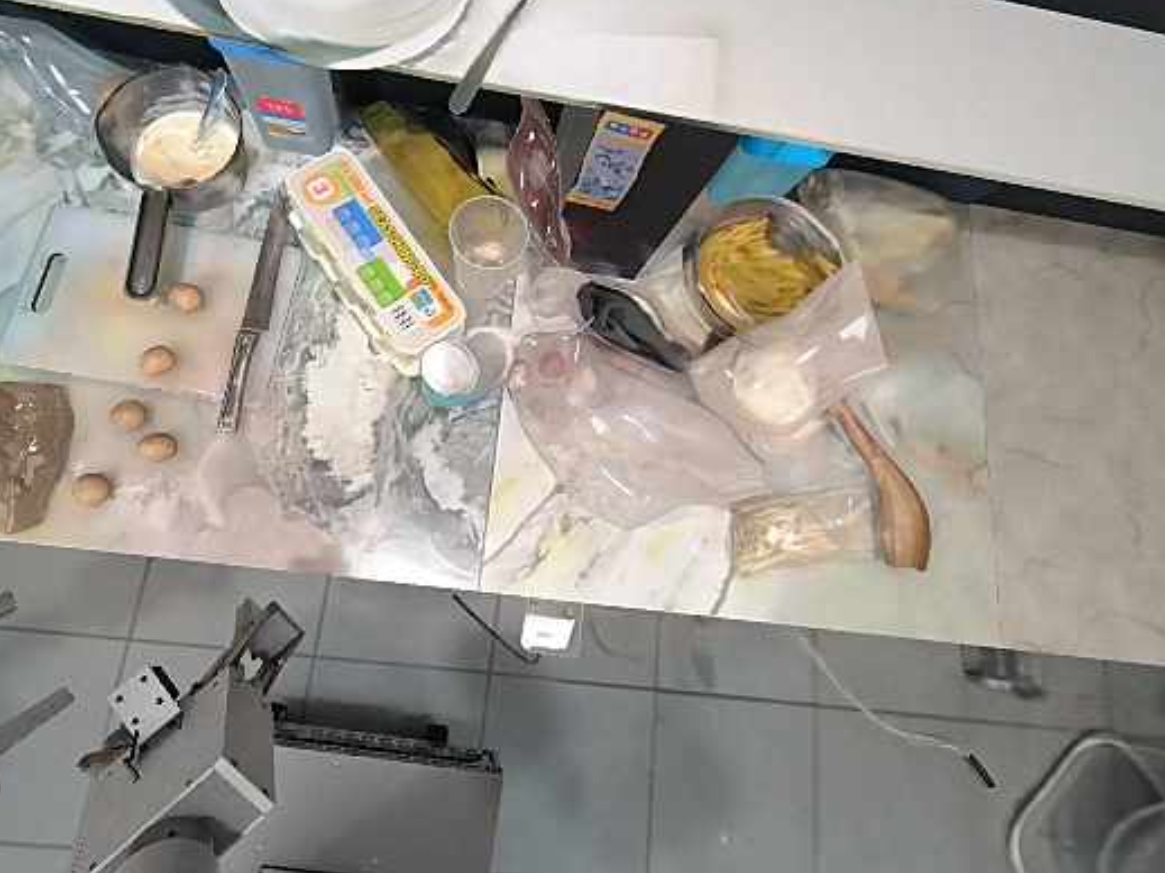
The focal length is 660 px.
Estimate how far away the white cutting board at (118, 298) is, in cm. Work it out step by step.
True span ≈ 24.1 cm
Endpoints: (27, 281), (242, 323)
Span in the image = sqrt((242 - 27)^2 + (323 - 281)^2) = 219 px
Depth = focal length * true span / span in the image = 660 * 24.1 / 219 = 72.6 cm
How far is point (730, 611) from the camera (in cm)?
76.6
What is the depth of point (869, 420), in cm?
84.8
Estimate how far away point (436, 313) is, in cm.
71.5
